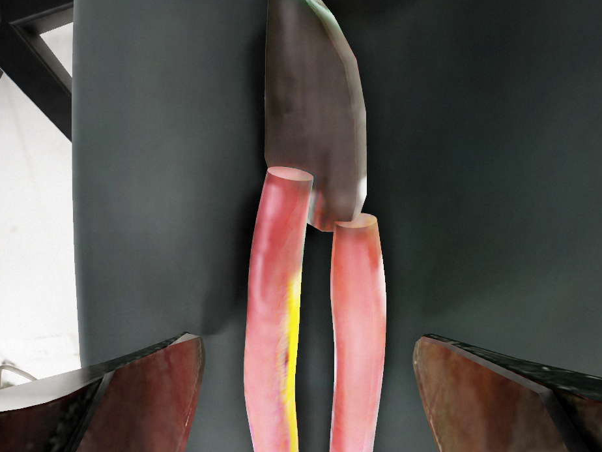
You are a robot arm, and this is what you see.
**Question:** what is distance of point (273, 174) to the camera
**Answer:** approx. 9.5 cm

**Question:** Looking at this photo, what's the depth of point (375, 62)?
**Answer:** approx. 11.0 cm

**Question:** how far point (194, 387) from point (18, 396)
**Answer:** approx. 5.8 cm

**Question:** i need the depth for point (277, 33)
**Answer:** approx. 9.4 cm

